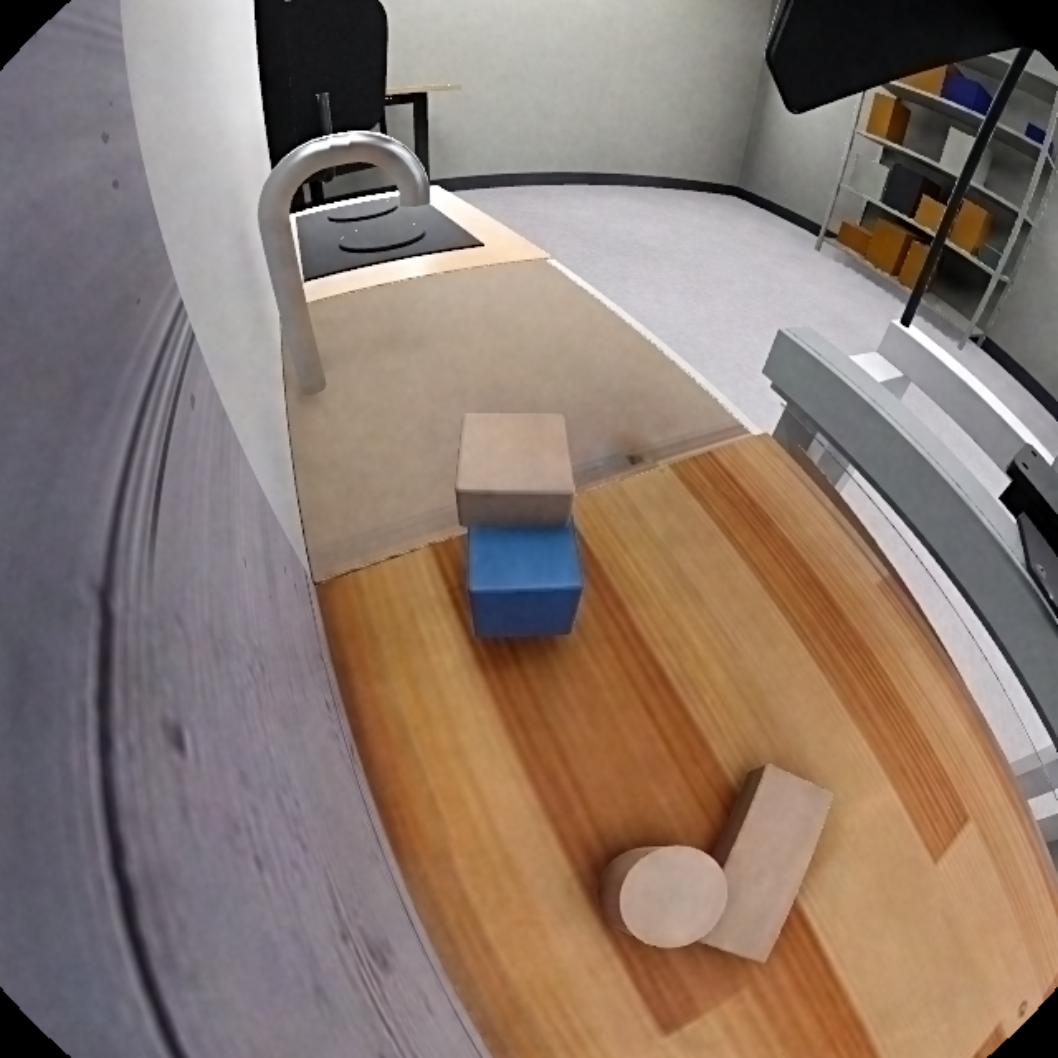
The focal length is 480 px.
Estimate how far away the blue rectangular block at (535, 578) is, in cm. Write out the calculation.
Actual span ≈ 2.8 cm
Edge pixels: (467, 588), (581, 572)
Span in pixels = √((581 − 467)² + (588 − 572)²) = 115 px
Depth = focal length × actual span ÷ span in pixels = 480 × 2.8 ÷ 115 = 11.7 cm
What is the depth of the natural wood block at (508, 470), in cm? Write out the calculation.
Actual span ≈ 2.8 cm
Edge pixels: (456, 470), (571, 470)
Span in pixels = 571 − 456 = 115 px
Depth = focal length × actual span ÷ span in pixels = 480 × 2.8 ÷ 115 = 11.7 cm
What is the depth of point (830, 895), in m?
0.105
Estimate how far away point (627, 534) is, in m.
0.195
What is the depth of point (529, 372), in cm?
26.5
